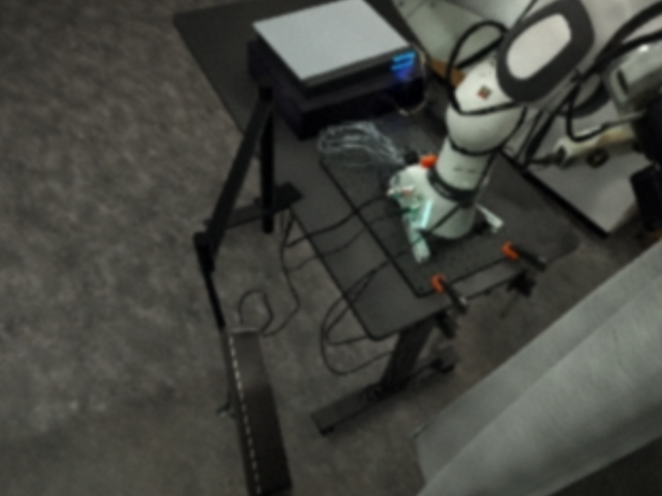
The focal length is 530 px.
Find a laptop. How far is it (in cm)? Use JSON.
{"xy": [350, 28], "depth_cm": 140.2}
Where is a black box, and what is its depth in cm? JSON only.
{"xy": [313, 116], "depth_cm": 131.2}
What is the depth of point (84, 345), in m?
1.950
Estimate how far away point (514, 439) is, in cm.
89.3
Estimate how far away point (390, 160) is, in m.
1.298
